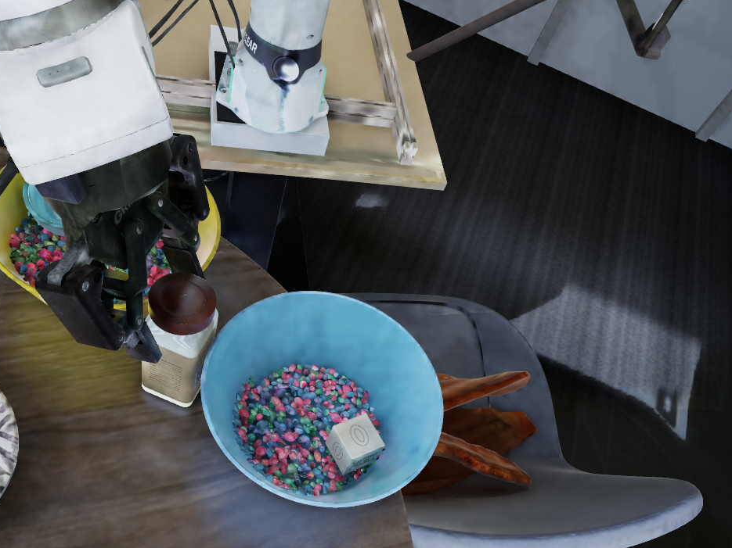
### What does the blue bowl @ [347, 324] measure across (m)?
Roughly 0.176 m.

